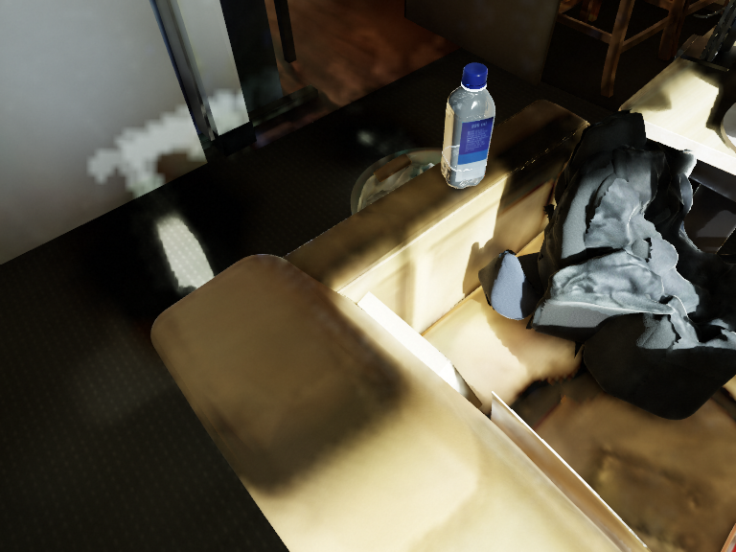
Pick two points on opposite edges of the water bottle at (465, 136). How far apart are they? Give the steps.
Actual size ~ 6.7 cm
Endpoints: (443, 133), (490, 140)
Size in the image = sqrt((490 - 443)**2 + (140 - 133)**2) = 48 px
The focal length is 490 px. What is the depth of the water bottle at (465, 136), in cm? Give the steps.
Distance from the camera = focal length * actual size / size in the image = 490 * 6.7 / 48 = 68.4 cm
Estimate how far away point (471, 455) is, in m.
0.364
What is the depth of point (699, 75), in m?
0.844
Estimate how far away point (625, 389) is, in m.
0.716
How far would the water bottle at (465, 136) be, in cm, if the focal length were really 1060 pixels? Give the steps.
Distance from the camera = focal length * actual size / size in the image = 1060 * 6.7 / 48 = 148.0 cm
